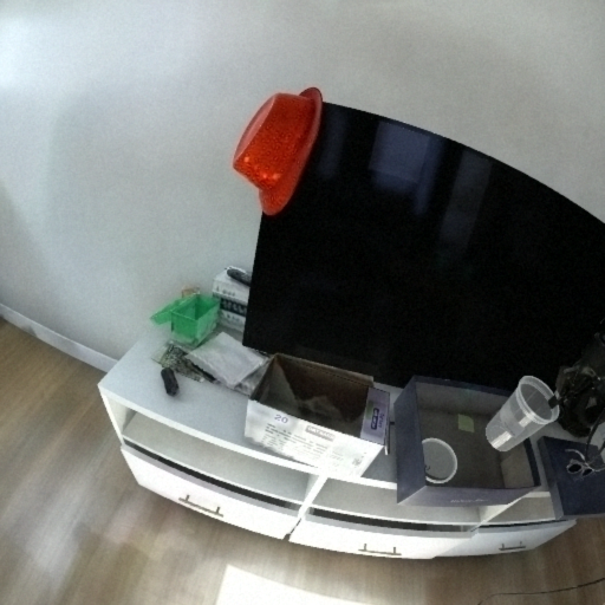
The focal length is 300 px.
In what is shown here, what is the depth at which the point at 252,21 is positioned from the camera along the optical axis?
541mm

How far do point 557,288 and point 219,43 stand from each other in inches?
41.18

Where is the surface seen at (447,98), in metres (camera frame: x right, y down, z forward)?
(0.361, -0.508, 0.581)

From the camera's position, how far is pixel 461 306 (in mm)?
606

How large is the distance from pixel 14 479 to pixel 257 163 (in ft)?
4.706

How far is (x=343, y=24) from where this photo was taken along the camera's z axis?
524 millimetres

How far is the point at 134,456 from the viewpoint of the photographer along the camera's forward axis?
67.6 centimetres

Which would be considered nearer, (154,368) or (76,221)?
(154,368)

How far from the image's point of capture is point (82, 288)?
1.062m

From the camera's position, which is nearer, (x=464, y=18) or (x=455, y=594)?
(x=464, y=18)

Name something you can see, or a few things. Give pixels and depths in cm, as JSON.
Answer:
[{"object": "red hat", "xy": [274, 136], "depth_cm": 44.1}, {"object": "green plastic bin", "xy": [189, 329], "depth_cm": 71.6}, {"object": "clear plastic tub", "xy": [531, 390], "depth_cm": 50.8}, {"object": "open white cardboard box", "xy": [346, 442], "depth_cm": 48.2}]

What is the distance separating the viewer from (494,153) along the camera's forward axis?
62.2cm

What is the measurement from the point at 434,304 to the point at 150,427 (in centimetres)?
79.4

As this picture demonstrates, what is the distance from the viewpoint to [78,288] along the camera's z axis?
106.6cm

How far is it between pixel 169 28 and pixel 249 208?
0.617m

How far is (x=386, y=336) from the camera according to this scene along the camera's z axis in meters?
0.671

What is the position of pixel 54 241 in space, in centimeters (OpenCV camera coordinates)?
(-103.9, -25.5, 96.6)

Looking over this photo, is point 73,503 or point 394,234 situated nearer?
point 394,234
